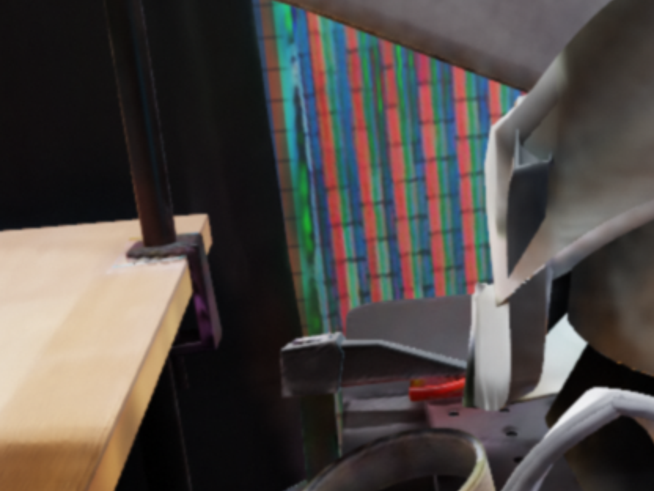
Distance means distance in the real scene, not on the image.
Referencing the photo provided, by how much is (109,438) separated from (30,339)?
0.550ft

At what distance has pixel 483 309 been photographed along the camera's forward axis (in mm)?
246

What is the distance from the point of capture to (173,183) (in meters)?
0.98

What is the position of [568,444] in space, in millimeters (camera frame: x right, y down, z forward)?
(36, 30, 143)

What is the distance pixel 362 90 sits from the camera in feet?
3.77

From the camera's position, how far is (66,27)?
913mm

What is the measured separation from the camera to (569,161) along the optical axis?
0.16m

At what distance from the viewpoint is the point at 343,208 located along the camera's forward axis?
119.0cm

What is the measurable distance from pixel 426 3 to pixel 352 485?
0.683 feet

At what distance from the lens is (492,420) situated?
478 millimetres

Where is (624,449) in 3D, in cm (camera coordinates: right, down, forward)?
(6.5, 4.4, 20.9)

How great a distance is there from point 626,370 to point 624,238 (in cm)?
3.7

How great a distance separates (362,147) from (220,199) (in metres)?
0.23

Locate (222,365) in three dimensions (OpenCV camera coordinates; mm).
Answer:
(-114, 133, 1084)

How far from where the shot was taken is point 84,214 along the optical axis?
0.96 metres

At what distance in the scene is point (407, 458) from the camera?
1.418ft
